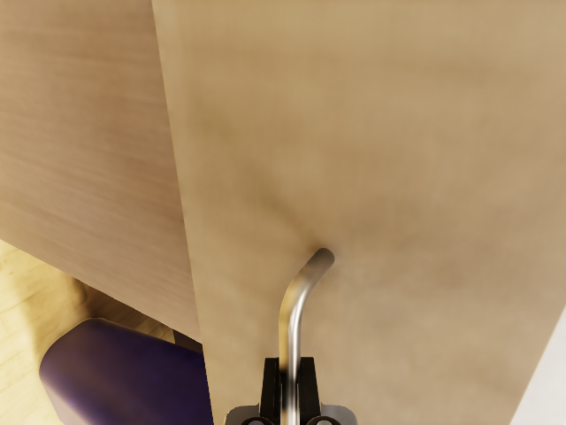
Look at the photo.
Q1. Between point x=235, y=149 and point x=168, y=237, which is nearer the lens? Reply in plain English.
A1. point x=235, y=149

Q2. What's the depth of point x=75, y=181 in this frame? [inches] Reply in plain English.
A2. Depth: 17.4 inches.

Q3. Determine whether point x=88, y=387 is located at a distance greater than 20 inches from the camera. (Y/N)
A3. Y

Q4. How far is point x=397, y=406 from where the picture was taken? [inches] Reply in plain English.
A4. Its depth is about 6.6 inches.

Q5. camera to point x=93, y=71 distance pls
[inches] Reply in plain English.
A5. 13.6 inches, roughly.

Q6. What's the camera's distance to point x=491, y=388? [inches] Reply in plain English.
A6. About 5.5 inches.

